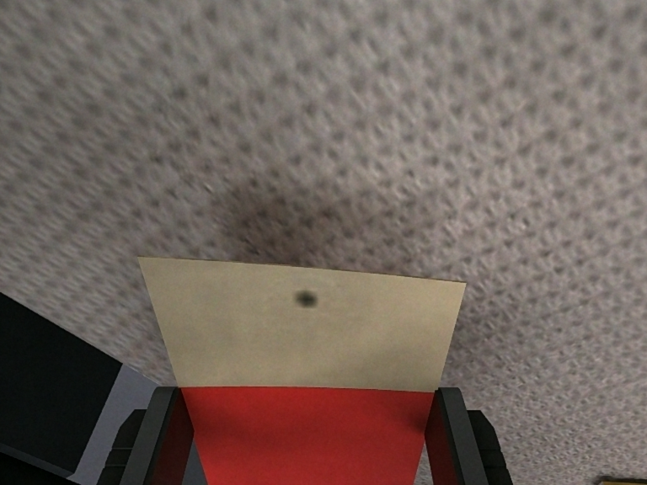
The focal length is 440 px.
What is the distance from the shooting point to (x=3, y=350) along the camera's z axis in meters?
0.271

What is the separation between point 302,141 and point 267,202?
2.5 centimetres

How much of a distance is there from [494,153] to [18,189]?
0.155 metres

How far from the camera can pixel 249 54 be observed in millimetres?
120

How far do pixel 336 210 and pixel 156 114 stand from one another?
6.4 cm

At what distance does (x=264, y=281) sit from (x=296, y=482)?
0.090 m

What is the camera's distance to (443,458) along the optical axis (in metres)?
0.107

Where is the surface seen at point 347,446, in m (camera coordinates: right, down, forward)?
(0.007, 0.062, 0.134)

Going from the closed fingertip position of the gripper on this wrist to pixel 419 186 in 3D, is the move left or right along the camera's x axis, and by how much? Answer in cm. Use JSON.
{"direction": "right", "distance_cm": 3.6}

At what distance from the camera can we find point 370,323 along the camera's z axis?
0.101 m

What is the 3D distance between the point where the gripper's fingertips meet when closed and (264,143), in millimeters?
79

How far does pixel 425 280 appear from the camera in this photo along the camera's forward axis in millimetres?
93

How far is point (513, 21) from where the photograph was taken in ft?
0.378

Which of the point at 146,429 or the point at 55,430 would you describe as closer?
the point at 146,429

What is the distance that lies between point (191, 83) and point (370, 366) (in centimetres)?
9.2

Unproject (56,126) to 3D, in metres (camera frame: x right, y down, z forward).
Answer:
(-0.080, -0.035, 0.132)

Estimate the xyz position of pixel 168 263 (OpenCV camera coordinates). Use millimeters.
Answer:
(-32, 4, 91)

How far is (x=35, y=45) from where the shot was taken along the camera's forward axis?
11.9 centimetres

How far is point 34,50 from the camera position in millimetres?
119

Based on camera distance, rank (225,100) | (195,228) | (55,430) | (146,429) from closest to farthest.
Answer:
(146,429) → (225,100) → (195,228) → (55,430)

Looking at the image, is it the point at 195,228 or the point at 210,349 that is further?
the point at 195,228

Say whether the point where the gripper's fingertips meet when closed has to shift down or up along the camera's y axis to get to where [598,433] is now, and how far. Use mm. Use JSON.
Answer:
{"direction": "down", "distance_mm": 57}

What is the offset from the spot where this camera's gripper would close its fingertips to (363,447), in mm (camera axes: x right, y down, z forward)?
(16, 16, 11)

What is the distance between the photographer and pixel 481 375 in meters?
0.206

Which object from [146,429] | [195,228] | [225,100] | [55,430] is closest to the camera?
[146,429]

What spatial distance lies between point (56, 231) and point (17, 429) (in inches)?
6.76

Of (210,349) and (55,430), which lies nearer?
(210,349)
